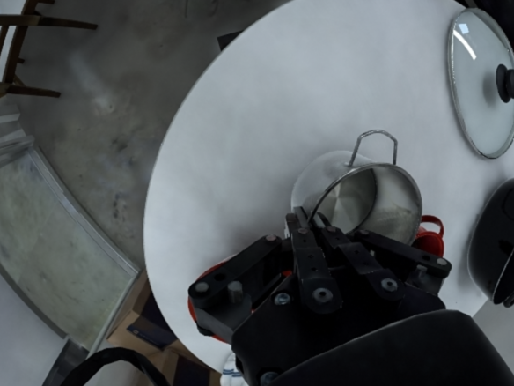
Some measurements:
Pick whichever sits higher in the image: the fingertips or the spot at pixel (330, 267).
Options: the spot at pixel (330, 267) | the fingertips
the fingertips

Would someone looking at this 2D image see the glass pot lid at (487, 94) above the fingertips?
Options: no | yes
yes

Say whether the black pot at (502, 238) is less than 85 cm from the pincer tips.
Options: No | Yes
Yes

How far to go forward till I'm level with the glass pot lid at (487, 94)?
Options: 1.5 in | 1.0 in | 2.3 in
2.3 in

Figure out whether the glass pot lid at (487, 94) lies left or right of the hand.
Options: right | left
right

